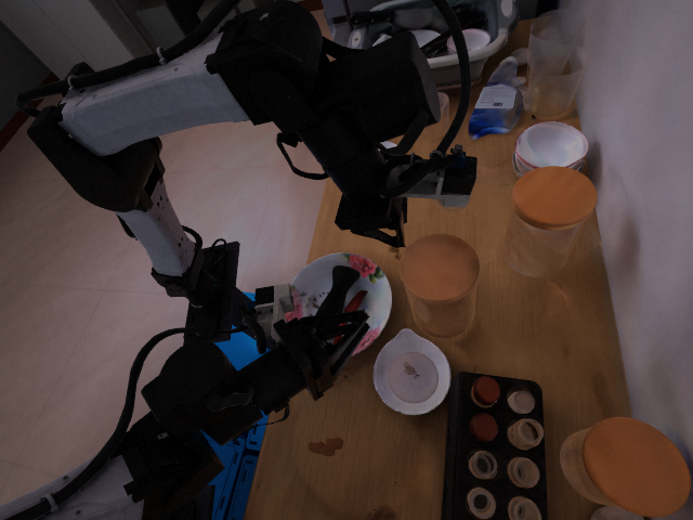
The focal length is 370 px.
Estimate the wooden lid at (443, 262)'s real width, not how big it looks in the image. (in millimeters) 101 millimeters.
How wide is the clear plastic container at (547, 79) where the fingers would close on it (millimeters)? 96 millimeters.
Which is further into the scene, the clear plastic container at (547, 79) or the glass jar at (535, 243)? The clear plastic container.
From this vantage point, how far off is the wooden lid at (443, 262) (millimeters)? 484 millimeters.
